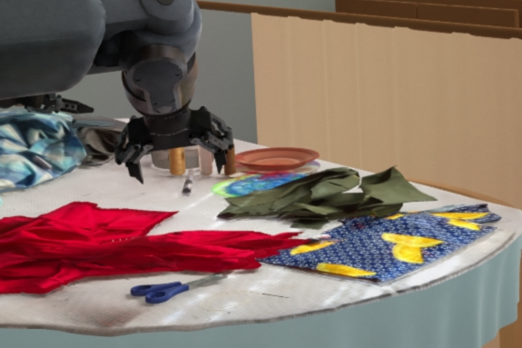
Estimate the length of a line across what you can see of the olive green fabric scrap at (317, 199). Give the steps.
Real size ≈ 26.3 cm
Endpoints: (226, 219), (408, 181)
Size in the image = √((408 - 226)² + (219 - 181)²) = 186 px
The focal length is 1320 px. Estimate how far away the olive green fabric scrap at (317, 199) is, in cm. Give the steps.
Depth = focal length × real size / size in the image = 1320 × 26.3 / 186 = 186.6 cm
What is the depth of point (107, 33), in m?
1.227
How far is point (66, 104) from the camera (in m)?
2.059
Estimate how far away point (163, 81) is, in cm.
125.6
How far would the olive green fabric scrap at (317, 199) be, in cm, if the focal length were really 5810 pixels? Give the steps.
Depth = focal length × real size / size in the image = 5810 × 26.3 / 186 = 821.5 cm
